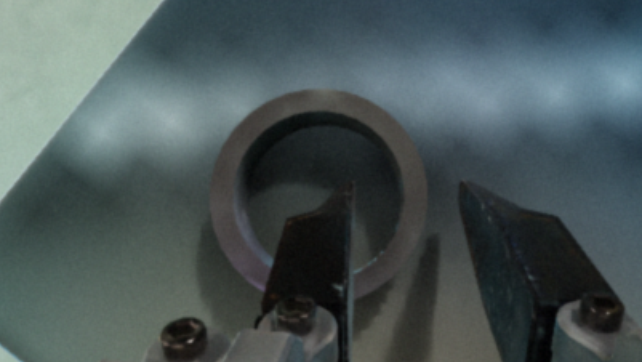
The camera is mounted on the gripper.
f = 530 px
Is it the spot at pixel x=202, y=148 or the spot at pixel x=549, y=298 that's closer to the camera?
the spot at pixel x=549, y=298

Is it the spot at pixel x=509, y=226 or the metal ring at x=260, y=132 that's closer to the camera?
the spot at pixel x=509, y=226

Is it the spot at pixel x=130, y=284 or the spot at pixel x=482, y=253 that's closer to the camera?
the spot at pixel x=482, y=253

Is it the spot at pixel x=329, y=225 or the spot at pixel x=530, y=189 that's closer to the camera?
the spot at pixel x=329, y=225

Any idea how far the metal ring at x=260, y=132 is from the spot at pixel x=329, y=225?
approx. 4.5 cm

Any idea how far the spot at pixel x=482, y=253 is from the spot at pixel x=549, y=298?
approx. 3.2 cm

